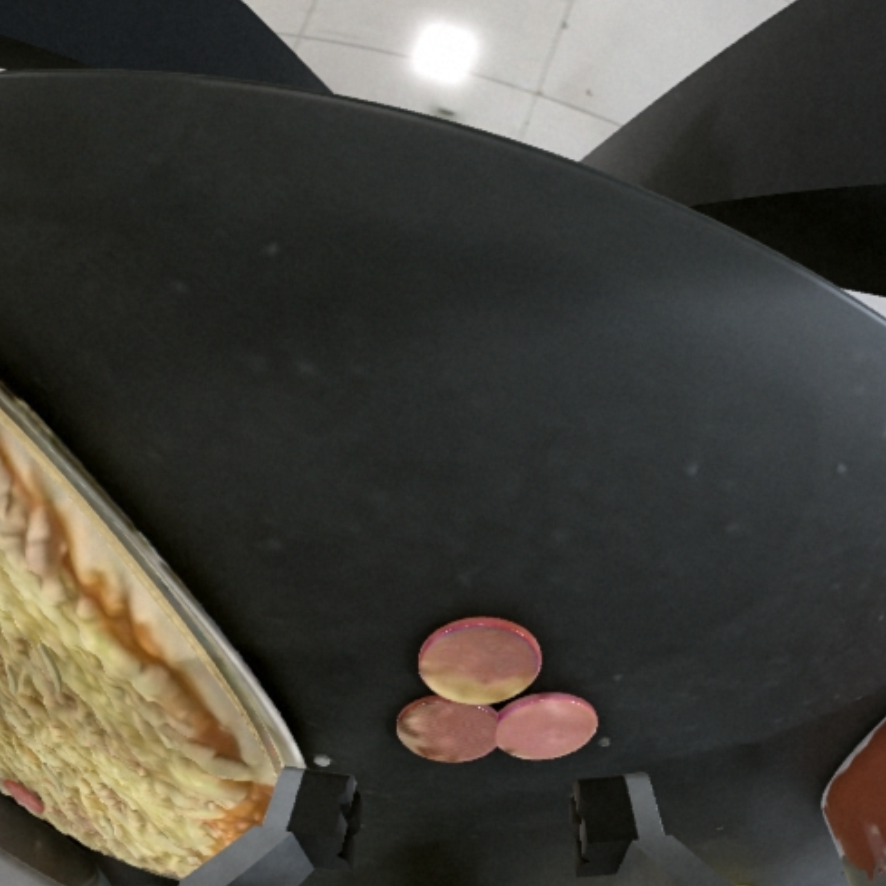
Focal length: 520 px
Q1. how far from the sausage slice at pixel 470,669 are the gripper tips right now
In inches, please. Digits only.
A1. 1.8

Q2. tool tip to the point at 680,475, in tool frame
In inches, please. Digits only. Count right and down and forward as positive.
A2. [+2.1, -2.0, +2.0]

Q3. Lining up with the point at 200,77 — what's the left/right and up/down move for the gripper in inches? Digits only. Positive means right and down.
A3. [-2.4, -5.9]

